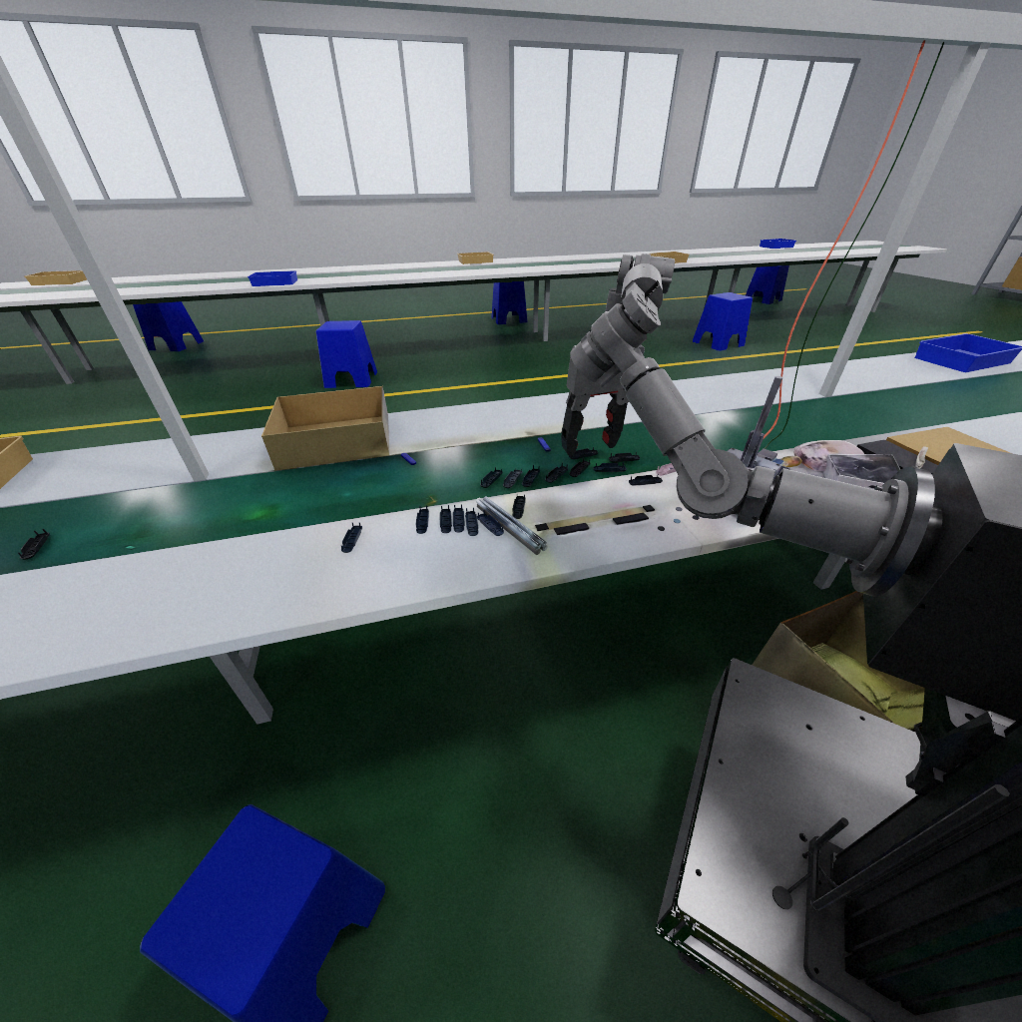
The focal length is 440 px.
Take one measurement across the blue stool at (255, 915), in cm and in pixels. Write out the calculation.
True span ≈ 29.5 cm
Edges: (192, 872), (323, 961)
Span in pixels = √((323 - 192)² + (961 - 872)²) = 158 px
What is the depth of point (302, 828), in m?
1.121
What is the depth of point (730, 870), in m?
0.713
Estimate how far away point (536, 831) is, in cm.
111.1
